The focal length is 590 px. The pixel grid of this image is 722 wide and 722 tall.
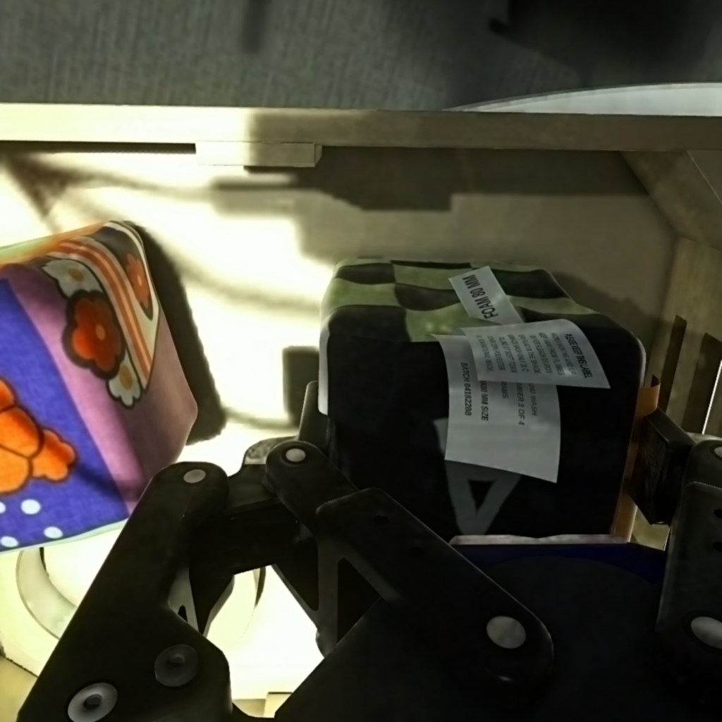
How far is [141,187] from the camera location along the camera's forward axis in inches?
7.95

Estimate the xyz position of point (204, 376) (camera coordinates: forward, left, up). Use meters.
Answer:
(0.229, 0.060, -0.006)

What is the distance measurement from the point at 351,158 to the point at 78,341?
10.6cm

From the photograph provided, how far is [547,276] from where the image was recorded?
0.186 meters

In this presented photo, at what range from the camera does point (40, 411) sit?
148 mm

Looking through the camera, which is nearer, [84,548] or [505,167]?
[505,167]

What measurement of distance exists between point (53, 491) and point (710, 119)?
19.7 centimetres

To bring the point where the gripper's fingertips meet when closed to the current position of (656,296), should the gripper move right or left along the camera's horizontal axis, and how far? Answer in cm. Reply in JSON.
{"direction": "right", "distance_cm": 8.1}

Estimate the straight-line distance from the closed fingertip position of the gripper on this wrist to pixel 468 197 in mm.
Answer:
75

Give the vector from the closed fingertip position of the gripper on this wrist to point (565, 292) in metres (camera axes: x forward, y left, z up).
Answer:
(0.004, -0.032, 0.031)

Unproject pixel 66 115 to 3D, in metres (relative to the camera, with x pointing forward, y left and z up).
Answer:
(0.149, 0.074, 0.061)

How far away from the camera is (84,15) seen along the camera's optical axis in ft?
2.682

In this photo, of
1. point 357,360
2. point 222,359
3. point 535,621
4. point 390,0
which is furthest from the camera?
point 390,0

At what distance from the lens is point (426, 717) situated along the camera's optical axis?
2.74 inches

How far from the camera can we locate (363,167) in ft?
0.660

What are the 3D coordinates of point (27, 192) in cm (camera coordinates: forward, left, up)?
(20.2, 11.3, 5.7)

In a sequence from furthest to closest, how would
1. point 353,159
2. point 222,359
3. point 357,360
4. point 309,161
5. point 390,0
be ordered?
1. point 390,0
2. point 222,359
3. point 353,159
4. point 309,161
5. point 357,360

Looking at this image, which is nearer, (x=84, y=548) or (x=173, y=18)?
(x=84, y=548)

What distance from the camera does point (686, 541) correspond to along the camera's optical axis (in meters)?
0.088

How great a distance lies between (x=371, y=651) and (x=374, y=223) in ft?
0.513

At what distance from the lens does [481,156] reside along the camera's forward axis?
0.659 feet

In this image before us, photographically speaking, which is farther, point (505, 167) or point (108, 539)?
point (108, 539)

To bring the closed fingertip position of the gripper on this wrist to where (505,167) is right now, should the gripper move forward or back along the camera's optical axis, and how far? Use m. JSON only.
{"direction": "forward", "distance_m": 0.029}

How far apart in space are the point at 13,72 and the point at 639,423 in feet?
3.253

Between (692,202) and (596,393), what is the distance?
0.083m

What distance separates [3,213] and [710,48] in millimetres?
978

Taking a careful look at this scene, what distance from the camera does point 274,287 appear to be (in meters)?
0.216
